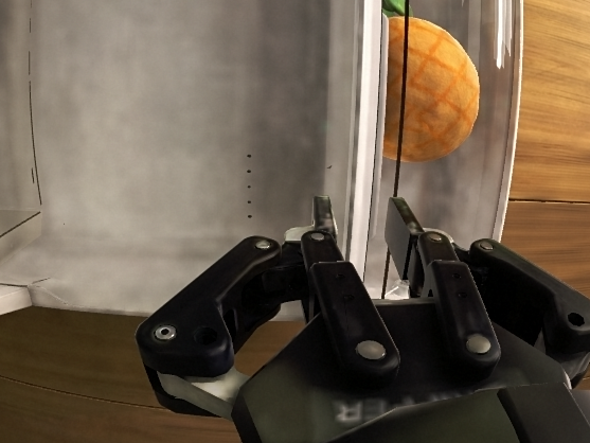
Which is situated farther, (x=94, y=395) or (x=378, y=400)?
(x=94, y=395)

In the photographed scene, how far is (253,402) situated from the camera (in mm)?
72

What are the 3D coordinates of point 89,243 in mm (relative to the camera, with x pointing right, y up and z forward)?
(-196, -21, 329)

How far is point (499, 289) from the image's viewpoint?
0.125 metres

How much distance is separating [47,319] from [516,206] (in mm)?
693

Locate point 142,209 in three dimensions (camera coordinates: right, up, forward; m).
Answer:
(-0.136, 0.010, 0.322)

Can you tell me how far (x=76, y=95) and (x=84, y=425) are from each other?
1.857 feet

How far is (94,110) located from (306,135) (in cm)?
18.6

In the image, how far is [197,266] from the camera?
315mm

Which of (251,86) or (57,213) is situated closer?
(251,86)

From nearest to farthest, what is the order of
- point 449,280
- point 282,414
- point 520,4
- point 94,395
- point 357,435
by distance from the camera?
1. point 357,435
2. point 282,414
3. point 449,280
4. point 520,4
5. point 94,395

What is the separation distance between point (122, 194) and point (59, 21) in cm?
17.1

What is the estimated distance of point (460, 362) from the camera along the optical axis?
0.074 meters

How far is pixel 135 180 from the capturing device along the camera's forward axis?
314mm

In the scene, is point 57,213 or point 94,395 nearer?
point 57,213

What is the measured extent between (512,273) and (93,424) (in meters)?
0.691

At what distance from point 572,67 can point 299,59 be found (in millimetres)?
404

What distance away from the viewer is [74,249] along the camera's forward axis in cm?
32.6

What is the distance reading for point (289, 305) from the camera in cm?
27.0

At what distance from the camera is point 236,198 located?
1.056ft

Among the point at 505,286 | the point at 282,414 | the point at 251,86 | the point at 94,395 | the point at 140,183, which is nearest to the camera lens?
the point at 282,414

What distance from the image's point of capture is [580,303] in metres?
0.091

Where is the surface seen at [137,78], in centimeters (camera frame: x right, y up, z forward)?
(-13.2, 11.8, 28.6)
